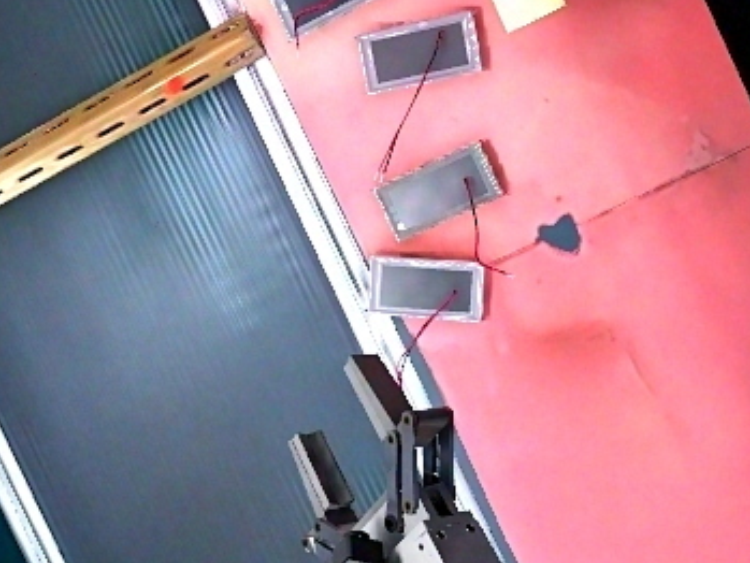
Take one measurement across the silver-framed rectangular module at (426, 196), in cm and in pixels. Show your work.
Actual size: about 11.1 cm
Edge pixels: (384, 216), (491, 167)
Size in pixels = sqrt((491 - 384)^2 + (216 - 167)^2) = 118 px
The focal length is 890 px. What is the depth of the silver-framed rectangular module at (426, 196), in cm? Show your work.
Distance = focal length * actual size / size in pixels = 890 * 11.1 / 118 = 83.7 cm
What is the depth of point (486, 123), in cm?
85.9
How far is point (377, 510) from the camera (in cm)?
54.2
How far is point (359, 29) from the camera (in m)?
0.87
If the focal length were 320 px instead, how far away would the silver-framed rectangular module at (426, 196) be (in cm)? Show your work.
Distance = focal length * actual size / size in pixels = 320 * 11.1 / 118 = 30.1 cm
